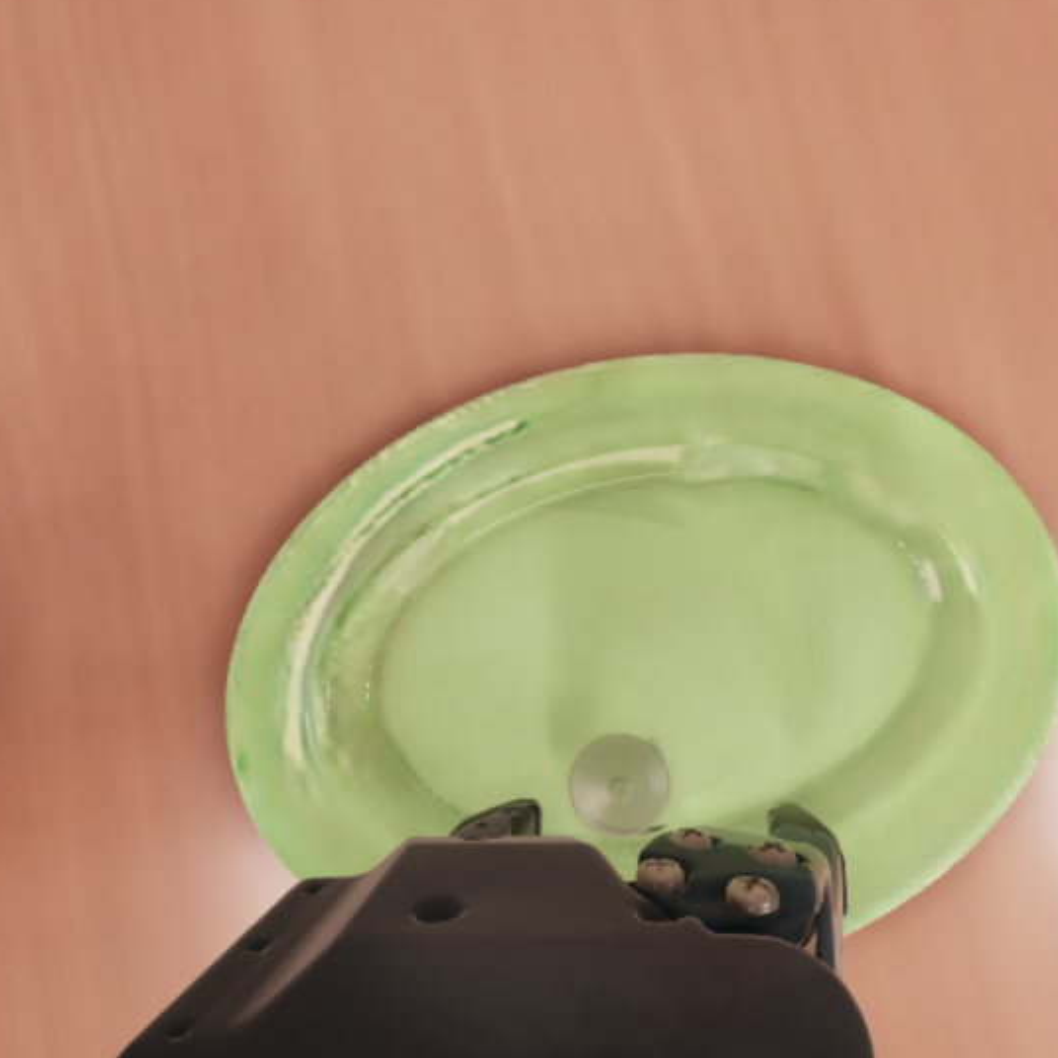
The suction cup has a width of 27 millimeters.
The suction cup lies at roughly 167 millimeters from the camera.
